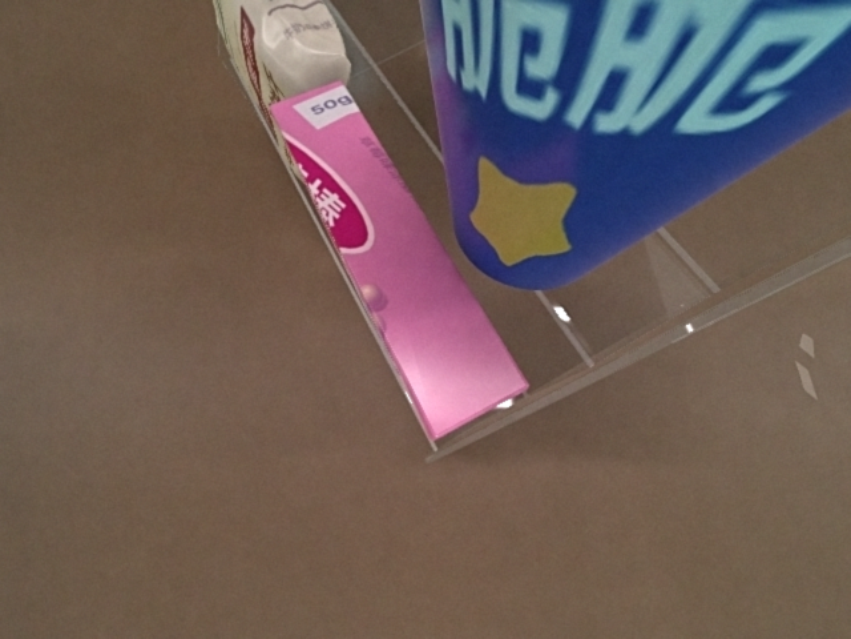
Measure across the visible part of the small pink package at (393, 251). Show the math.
Real size ≈ 3.1 cm
Edges: (348, 274), (434, 231)
Apparent size = √((434 − 348)² + (274 − 231)²) = 96 px
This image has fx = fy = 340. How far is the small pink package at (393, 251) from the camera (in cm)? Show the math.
Depth = focal length × real size / apparent size = 340 × 3.1 / 96 = 11.0 cm
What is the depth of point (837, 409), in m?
0.199
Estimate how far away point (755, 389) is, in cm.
20.6
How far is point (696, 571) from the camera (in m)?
0.183
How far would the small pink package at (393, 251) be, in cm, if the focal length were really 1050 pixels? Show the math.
Depth = focal length × real size / apparent size = 1050 × 3.1 / 96 = 33.9 cm
